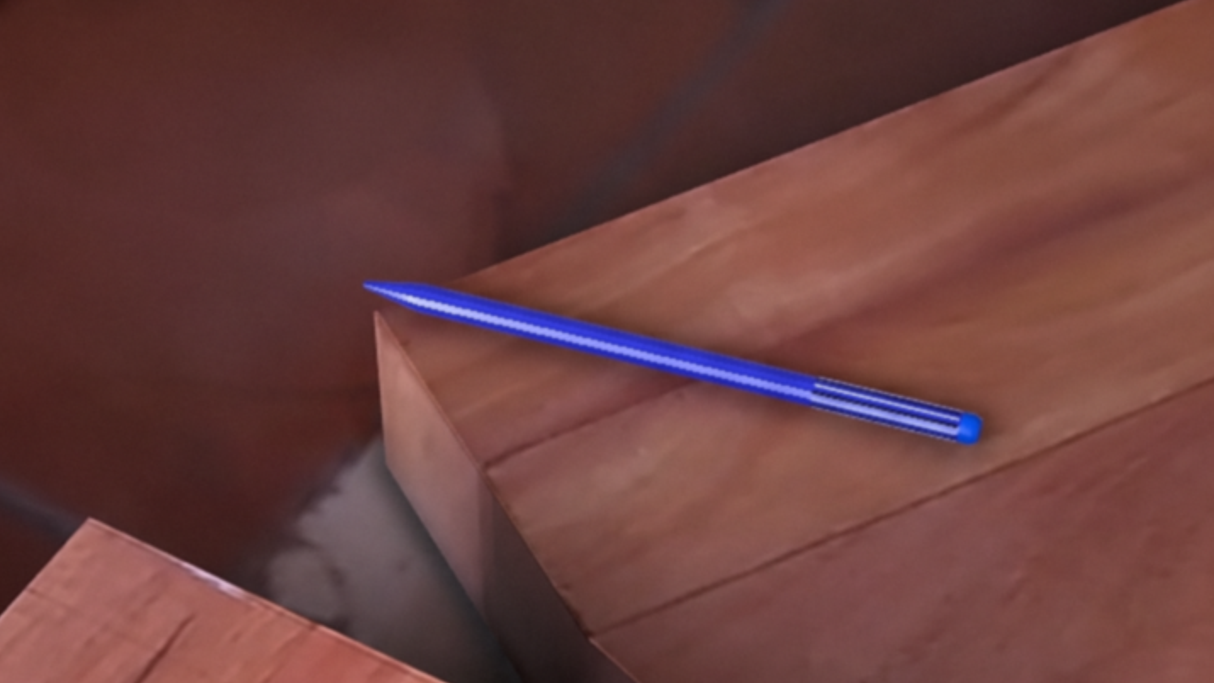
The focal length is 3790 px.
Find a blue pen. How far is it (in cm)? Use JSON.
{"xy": [734, 376], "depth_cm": 82.8}
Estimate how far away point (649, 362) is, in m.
0.83
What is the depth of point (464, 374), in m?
0.84
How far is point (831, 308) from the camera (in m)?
0.85
